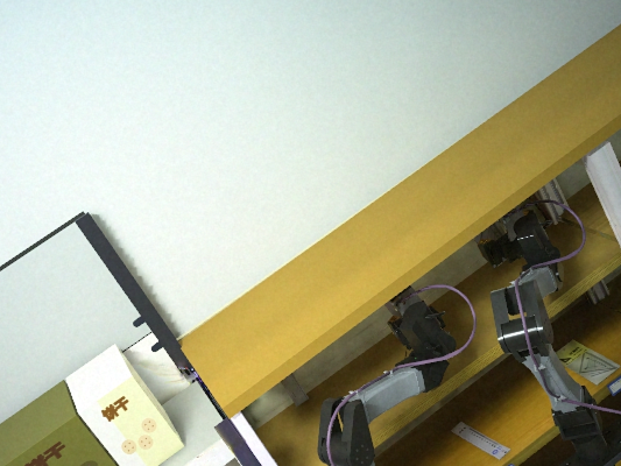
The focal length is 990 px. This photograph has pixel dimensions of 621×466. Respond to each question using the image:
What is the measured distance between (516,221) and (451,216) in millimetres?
174

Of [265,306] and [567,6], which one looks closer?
[265,306]

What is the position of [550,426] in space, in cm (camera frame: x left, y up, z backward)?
(-54.3, -43.9, -224.8)

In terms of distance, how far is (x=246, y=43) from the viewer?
2138 mm

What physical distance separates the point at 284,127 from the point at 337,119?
127 mm

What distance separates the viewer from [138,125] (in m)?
2.10

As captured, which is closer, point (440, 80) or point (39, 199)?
point (39, 199)

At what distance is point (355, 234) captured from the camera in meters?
2.22

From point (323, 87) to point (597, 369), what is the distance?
91.5cm

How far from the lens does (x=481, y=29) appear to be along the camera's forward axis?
2.33 meters

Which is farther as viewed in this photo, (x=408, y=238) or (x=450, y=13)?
(x=450, y=13)

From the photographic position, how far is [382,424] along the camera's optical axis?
2102 mm

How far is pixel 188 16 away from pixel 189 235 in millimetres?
473

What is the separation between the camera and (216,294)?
7.384 ft

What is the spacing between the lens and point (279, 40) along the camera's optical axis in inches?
85.13

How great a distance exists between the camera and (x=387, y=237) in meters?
2.14

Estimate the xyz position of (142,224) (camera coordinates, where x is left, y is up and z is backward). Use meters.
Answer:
(0.363, 0.019, -2.152)

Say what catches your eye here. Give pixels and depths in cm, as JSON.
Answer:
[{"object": "biscuit box", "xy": [120, 422], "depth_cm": 196.2}, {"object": "ruler", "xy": [470, 436], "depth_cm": 235.5}]
